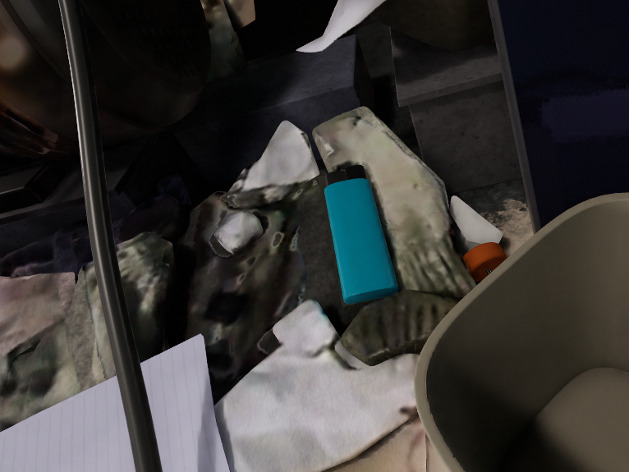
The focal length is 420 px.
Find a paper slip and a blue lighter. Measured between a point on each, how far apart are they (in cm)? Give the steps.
Paper slip: at (359, 2), depth ≈ 19.8 cm
Blue lighter: at (360, 250), depth ≈ 19.8 cm
Difference in the image plane ≈ 11.7 cm
Depth difference = 19.8 - 19.8 = 0.0 cm
Total distance = √(difference in the image plane² + depth difference²) = √(11.7² + 0.0²) = 11.7 cm
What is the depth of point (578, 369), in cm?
17.0
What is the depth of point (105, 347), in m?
0.220
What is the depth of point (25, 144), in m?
0.247
